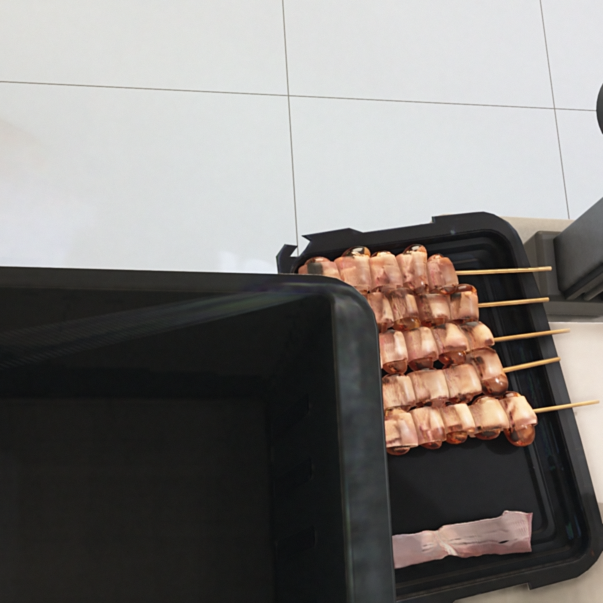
Query: I need to know which is nearer the camera, the bacon skewer near (419, 421) or the spot at (180, 294). Reply in plain English.
Result: The nearer one is the spot at (180, 294).
Query: How far into the scene is the spot at (34, 483), counting from the camera? Reply in plain English.
Result: Depth: 1.22 m.
Query: Tell me how far into the scene the spot at (501, 271) sits, measured from the camera. Reply in plain English.
Result: Approximately 1.38 m.
Query: Please report the distance between the lens and the spot at (224, 459). Reply in plain English.
Result: Close to 1.27 m.
Query: Say the depth of the spot at (497, 513). Reply in plain English.
Result: I'd say 1.31 m.
Query: Kindly provide the distance between the spot at (34, 483) and the bacon skewer near (419, 421). Reply in plain English.
Result: Around 0.40 m.
Query: I'd like to know which is nearer the camera: the spot at (85, 422) or the spot at (317, 279). Reply in plain English.
Result: The nearer one is the spot at (317, 279).
